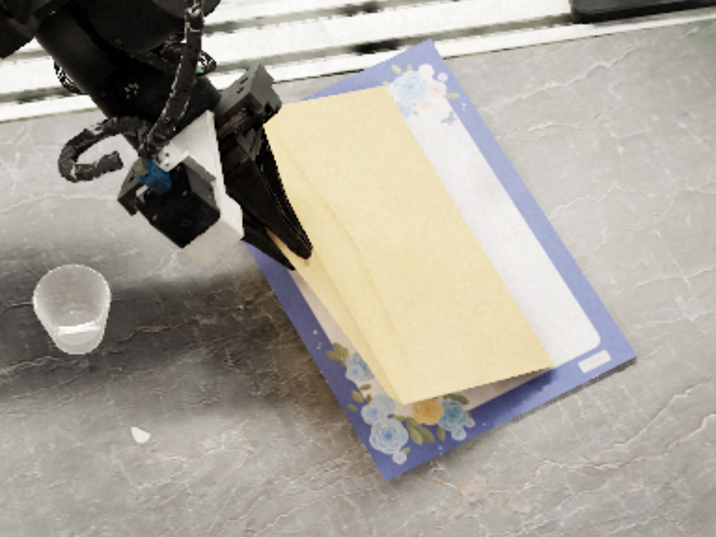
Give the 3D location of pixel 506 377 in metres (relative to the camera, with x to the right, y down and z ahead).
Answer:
(0.087, 0.064, 1.684)

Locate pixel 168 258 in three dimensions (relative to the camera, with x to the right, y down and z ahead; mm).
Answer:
(-115, -6, 1746)

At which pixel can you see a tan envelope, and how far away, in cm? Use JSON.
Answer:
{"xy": [340, 189], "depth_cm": 172.8}

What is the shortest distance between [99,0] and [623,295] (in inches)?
15.13

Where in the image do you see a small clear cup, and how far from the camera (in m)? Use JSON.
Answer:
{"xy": [77, 301], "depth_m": 1.717}

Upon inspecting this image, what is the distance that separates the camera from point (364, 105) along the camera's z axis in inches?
70.08

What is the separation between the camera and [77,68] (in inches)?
63.22

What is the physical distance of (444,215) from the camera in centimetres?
174.7

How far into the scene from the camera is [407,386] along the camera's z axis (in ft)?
5.425

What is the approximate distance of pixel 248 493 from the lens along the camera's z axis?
1.673 meters

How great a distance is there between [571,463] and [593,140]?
0.220 m

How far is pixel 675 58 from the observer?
1.813m

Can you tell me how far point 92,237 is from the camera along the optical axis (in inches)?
68.98

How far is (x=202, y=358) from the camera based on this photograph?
1714 millimetres
